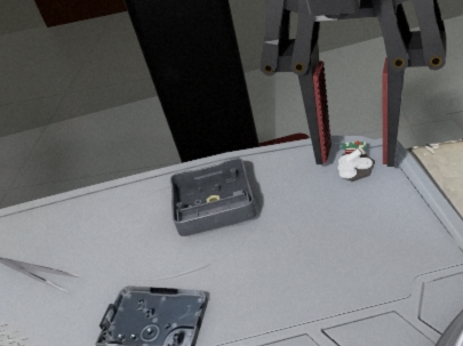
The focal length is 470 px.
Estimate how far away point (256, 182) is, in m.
0.35
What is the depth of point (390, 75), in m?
0.28
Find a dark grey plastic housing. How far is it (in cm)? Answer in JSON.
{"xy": [224, 178], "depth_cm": 35.7}
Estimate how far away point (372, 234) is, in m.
0.29
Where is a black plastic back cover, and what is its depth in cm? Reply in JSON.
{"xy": [167, 323], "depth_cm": 26.9}
